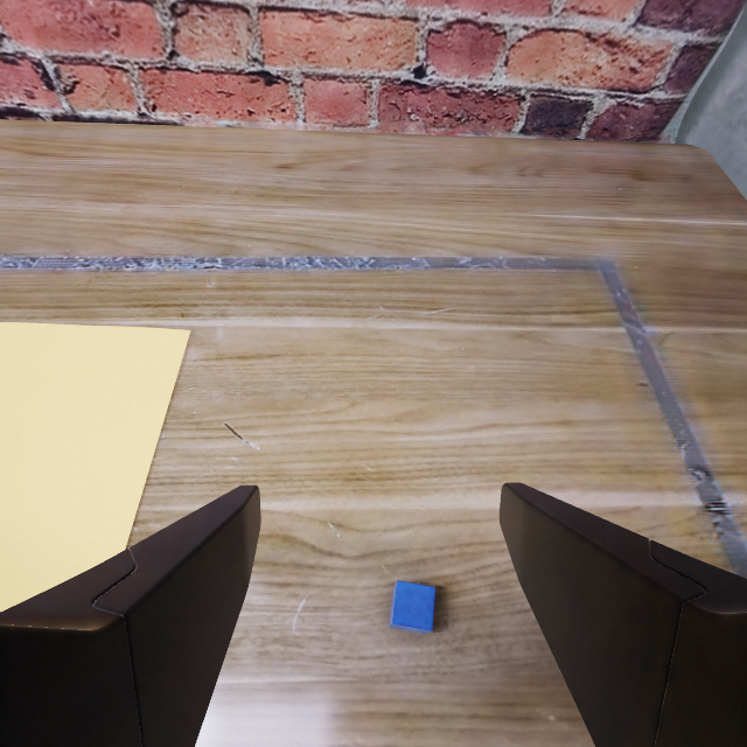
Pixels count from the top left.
right shift needed to reach the blue block at x=411, y=600? Write 1 for yes and 0 for no.
1
find the forward offset of the blue block at x=411, y=600 from the fingertips along the gripper's axis
A rough figure will do.
6 inches
Do you know how far the fingertips are from point x=168, y=458? A rough figure will do.
12 inches
For point x=614, y=323, what's the left/right correction for the gripper? A rough figure will do.
10 inches right
Fingertips: closer than 4.4 inches to point x=431, y=711? Write 1 for yes and 0 for no.
0
find the forward offset of point x=614, y=323 from the fingertips along the gripper's axis
A rough figure will do.
14 inches
